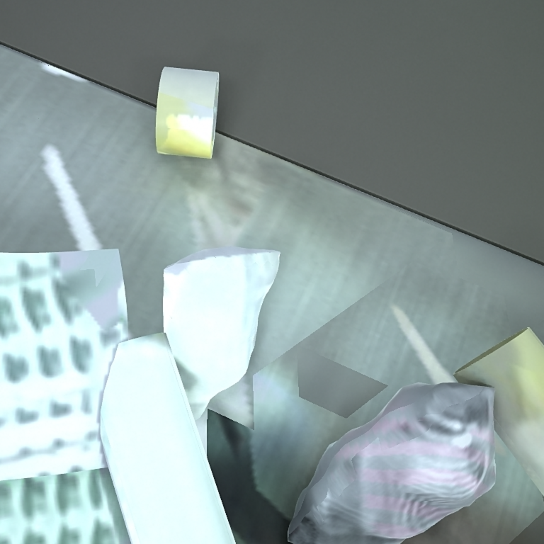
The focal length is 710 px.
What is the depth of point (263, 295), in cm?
48.6
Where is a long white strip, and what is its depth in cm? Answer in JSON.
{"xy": [178, 487], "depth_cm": 42.3}
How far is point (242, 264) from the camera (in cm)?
47.0
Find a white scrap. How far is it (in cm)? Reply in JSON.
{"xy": [219, 280], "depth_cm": 46.3}
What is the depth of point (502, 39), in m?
0.704
